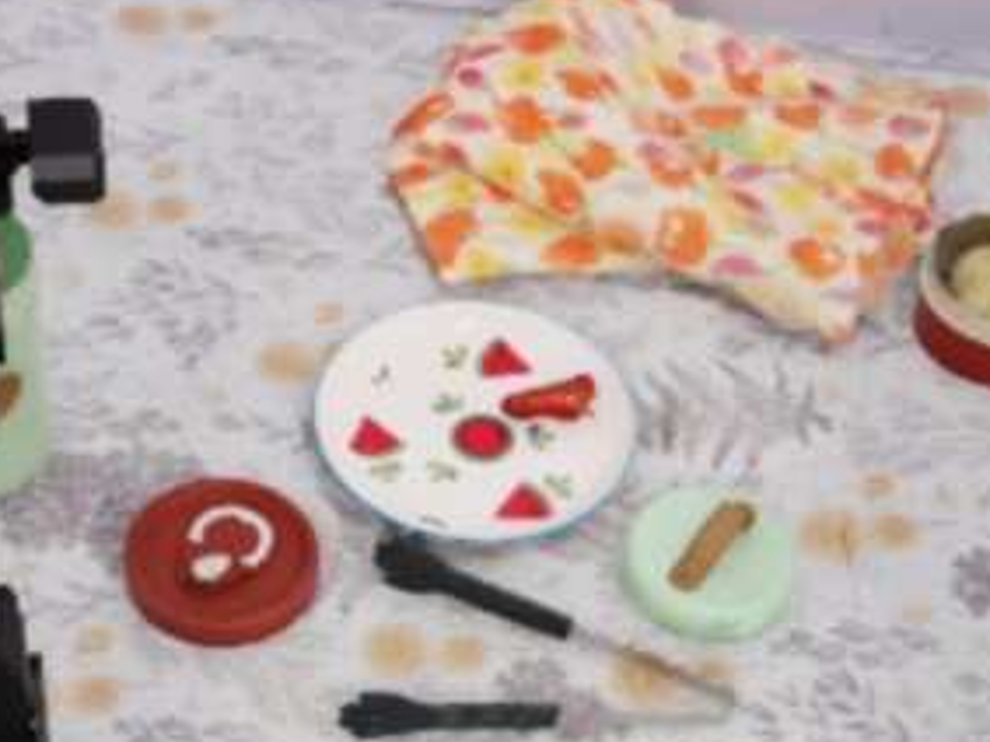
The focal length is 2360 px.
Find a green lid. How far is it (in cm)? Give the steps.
Location: (729, 572)
Edges: (615, 565), (796, 565)
Apparent size = 796 − 615 = 181 px
Physical size ≈ 11.0 cm
Distance from the camera = focal length × physical size ÷ apparent size = 2360 × 11.0 ÷ 181 = 143.4 cm
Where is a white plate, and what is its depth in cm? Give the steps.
Location: (442, 421)
Edges: (312, 423), (635, 423)
Apparent size = 635 − 312 = 323 px
Physical size ≈ 20.5 cm
Distance from the camera = focal length × physical size ÷ apparent size = 2360 × 20.5 ÷ 323 = 149.8 cm
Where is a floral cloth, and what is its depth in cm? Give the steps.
Location: (599, 176)
Edges: (416, 102), (929, 181)
Apparent size = √((929 − 416)² + (181 − 102)²) = 519 px
Physical size ≈ 36.6 cm
Distance from the camera = focal length × physical size ÷ apparent size = 2360 × 36.6 ÷ 519 = 166.4 cm
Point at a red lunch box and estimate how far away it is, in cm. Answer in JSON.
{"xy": [939, 334], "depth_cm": 156.3}
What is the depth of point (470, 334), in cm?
154.3
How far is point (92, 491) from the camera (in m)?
1.445
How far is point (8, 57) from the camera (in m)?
1.684
